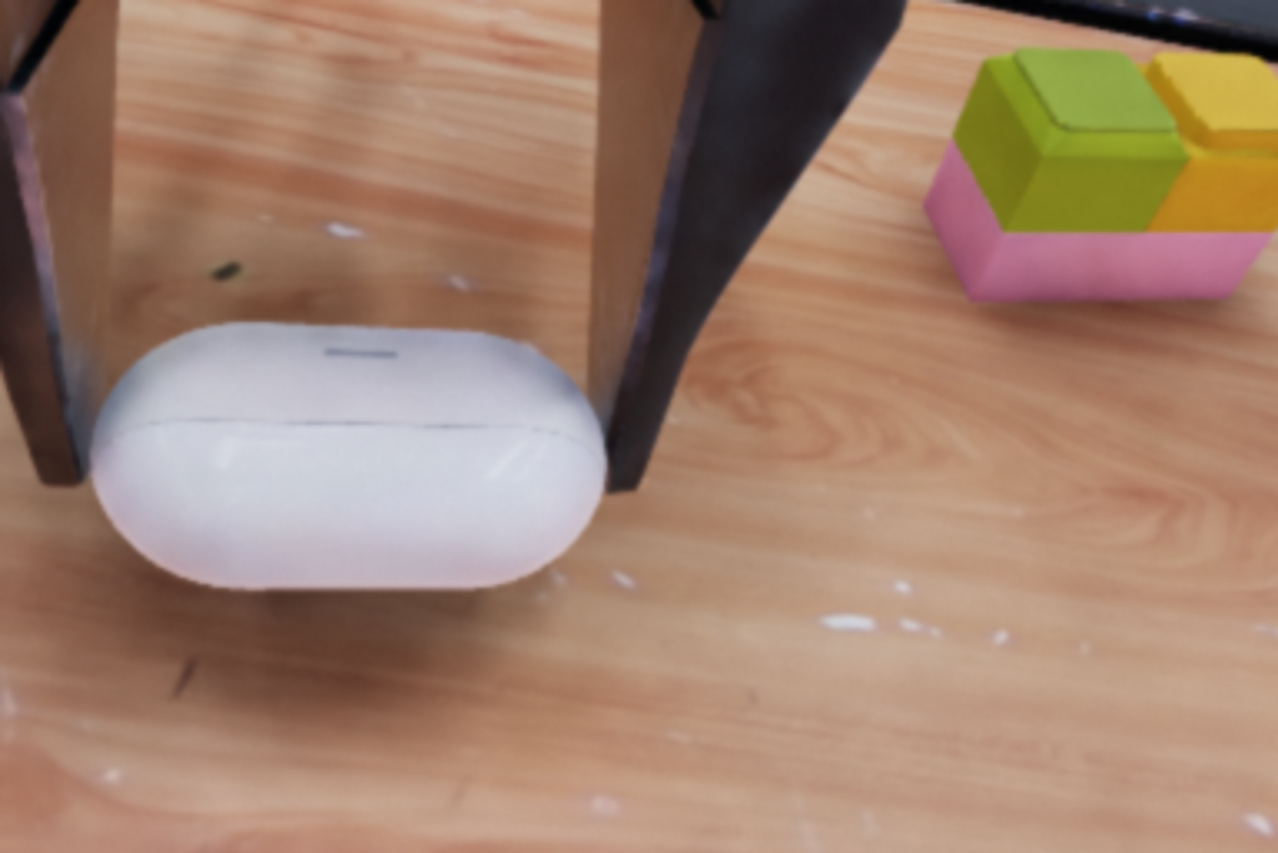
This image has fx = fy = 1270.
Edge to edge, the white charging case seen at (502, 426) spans four centimetres.
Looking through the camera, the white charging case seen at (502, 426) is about seventeen centimetres away.
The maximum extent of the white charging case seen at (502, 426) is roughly seven centimetres.
